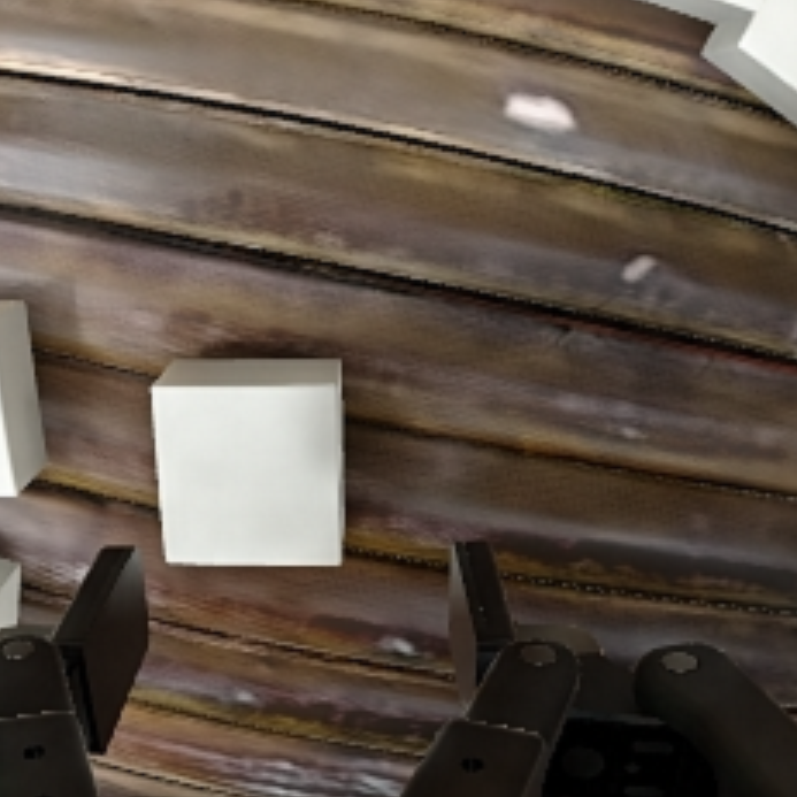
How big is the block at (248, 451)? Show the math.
True size ≈ 5.2 cm
Edges: (248, 359), (248, 565)
Size in pixels = 565 − 359 = 206 px
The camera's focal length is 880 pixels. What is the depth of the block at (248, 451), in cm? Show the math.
Depth = focal length × true size ÷ size in pixels = 880 × 5.2 ÷ 206 = 22.2 cm
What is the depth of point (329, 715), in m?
0.254
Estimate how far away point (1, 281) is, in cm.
23.0
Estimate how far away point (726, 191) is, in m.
0.221
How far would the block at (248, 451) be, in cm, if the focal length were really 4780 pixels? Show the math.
Depth = focal length × true size ÷ size in pixels = 4780 × 5.2 ÷ 206 = 120.7 cm
